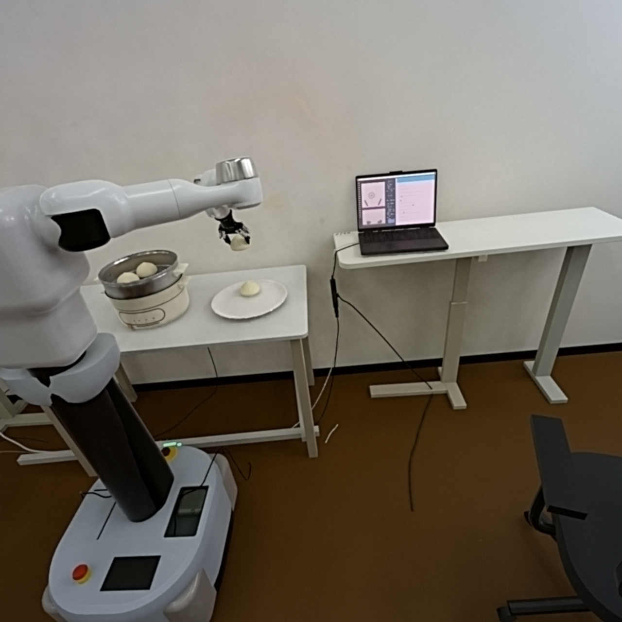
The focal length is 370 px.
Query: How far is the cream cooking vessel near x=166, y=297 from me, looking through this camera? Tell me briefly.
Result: Maybe 1.43 m.
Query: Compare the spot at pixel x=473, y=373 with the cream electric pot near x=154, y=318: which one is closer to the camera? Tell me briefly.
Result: Looks like the cream electric pot near x=154, y=318.
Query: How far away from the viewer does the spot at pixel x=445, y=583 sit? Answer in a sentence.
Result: It's about 1.28 m away.
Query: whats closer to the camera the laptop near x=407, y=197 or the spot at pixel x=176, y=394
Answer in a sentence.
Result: I'd say the laptop near x=407, y=197.
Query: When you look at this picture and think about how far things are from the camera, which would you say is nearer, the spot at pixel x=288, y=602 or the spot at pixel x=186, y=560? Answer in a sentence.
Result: The spot at pixel x=186, y=560 is closest.
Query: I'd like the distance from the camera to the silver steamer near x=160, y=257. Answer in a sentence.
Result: I'd estimate 1.60 m.
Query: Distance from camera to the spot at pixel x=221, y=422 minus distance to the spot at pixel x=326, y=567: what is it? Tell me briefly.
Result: By about 0.64 m.
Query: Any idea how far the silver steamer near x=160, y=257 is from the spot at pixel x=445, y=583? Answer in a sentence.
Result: The distance is about 1.65 m.
